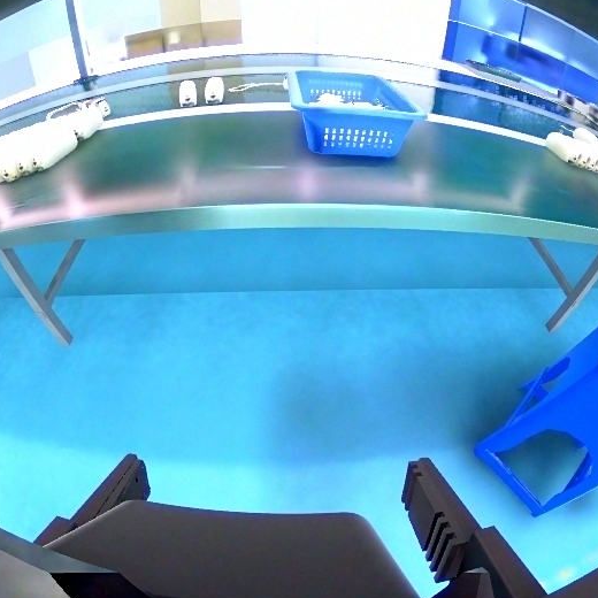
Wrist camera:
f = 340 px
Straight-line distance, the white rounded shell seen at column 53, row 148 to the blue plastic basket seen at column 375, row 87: 52.5 cm.
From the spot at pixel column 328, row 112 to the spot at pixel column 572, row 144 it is 54.8 cm.
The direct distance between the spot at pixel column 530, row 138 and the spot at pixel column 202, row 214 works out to 69.6 cm.
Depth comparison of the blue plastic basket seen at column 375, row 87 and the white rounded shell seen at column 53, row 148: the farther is the blue plastic basket.
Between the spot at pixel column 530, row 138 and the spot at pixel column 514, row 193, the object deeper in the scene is the spot at pixel column 530, row 138.
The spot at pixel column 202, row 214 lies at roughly 31.3 cm from the camera.
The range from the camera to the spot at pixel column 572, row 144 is 46.9 cm.
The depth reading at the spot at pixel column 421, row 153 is 41.4 cm.
